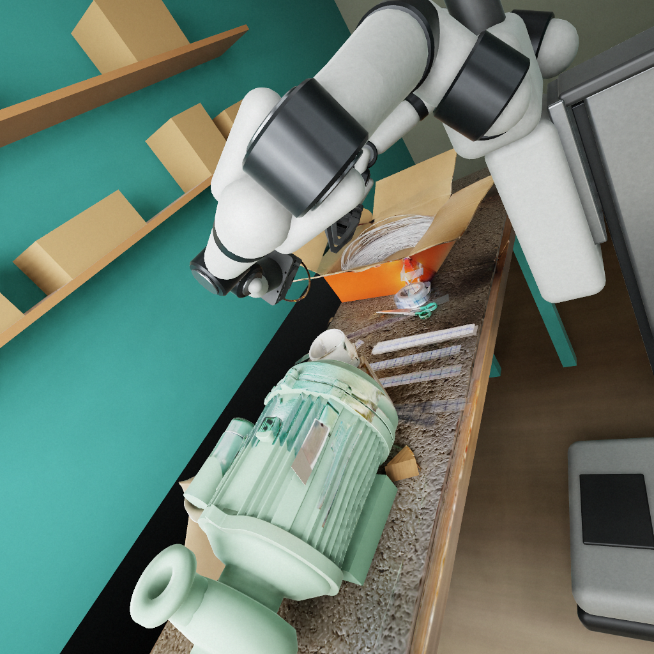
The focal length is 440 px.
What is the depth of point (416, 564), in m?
0.54
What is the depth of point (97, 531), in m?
1.21
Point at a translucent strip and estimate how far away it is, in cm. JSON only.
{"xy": [423, 408], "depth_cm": 74.7}
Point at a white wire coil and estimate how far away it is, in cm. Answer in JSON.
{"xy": [384, 243], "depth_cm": 134.4}
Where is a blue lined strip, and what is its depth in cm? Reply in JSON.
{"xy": [379, 365], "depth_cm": 92.1}
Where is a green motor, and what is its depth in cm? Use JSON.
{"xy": [300, 472], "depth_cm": 51.3}
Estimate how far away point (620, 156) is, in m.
0.57
